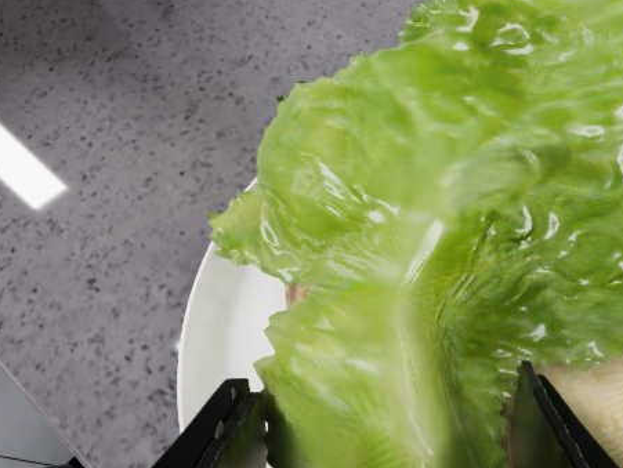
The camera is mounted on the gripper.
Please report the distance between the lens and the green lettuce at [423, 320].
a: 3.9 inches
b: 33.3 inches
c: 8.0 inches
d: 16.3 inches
a: 3.9 inches
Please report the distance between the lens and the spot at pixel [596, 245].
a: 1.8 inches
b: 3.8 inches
b: 3.8 inches
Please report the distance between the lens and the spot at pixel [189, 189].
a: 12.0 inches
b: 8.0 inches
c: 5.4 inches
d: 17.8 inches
b: 8.0 inches
